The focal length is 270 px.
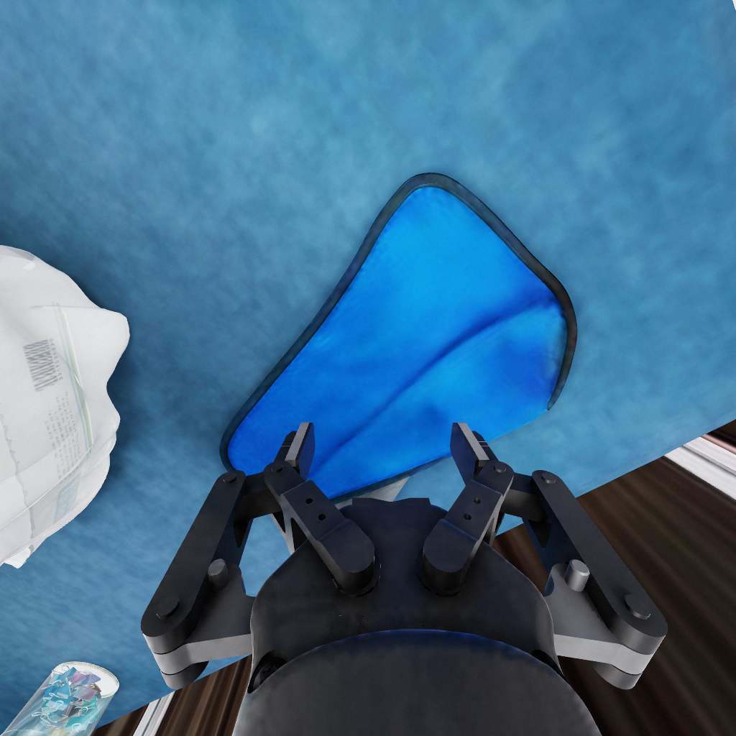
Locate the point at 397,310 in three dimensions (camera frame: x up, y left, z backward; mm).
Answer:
(41, -22, -196)

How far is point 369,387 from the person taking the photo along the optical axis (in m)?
0.217

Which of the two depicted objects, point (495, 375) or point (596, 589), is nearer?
point (596, 589)

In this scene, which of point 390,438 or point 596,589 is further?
point 390,438

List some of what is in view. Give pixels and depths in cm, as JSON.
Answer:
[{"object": "clear round jar", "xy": [83, 702], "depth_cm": 34.4}]

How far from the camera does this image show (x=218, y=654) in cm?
7.4

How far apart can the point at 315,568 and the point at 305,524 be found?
13 mm

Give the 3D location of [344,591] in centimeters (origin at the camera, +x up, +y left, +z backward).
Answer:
(-6.3, 0.7, -7.6)

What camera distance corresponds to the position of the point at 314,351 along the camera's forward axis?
20.9 cm

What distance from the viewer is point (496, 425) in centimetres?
22.6

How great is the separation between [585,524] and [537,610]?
4.0cm

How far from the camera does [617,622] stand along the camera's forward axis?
0.071 meters

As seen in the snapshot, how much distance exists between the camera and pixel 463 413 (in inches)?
8.54

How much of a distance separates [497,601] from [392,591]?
29 millimetres

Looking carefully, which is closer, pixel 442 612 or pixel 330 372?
pixel 442 612

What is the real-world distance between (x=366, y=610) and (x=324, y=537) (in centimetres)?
2.1

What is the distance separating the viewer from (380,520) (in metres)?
0.099

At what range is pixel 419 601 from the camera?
0.075 metres
